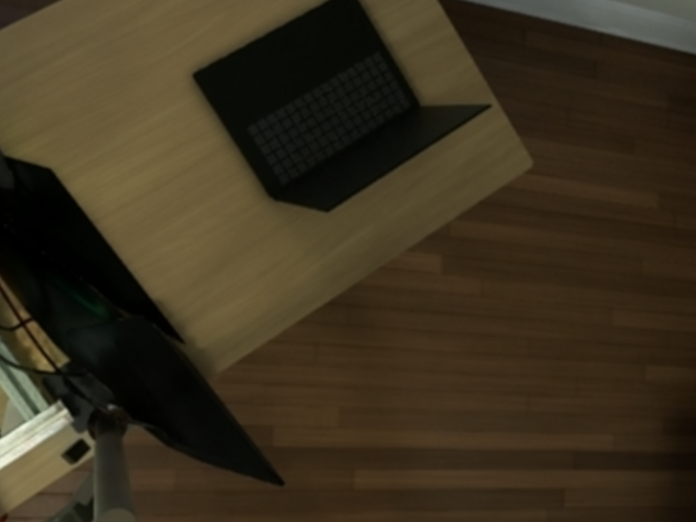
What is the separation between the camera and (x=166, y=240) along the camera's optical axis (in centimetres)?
137.7

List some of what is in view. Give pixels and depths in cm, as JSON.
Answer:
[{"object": "laptop", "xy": [332, 91], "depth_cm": 146.5}]

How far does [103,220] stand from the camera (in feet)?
4.43

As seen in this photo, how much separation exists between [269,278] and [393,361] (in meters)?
1.04

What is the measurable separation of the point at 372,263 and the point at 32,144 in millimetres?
581

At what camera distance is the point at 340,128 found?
1464 mm

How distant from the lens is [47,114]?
133.7 centimetres

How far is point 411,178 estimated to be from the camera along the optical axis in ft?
4.99

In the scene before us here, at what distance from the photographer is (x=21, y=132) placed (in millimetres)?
1323

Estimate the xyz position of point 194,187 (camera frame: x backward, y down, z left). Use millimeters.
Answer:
(-1398, -120, 250)

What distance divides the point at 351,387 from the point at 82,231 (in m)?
1.17

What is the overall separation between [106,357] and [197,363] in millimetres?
157

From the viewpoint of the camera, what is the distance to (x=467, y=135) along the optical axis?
1563 mm

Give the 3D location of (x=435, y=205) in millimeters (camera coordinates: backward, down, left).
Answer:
(-1531, -101, -161)

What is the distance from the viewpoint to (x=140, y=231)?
1.37 metres
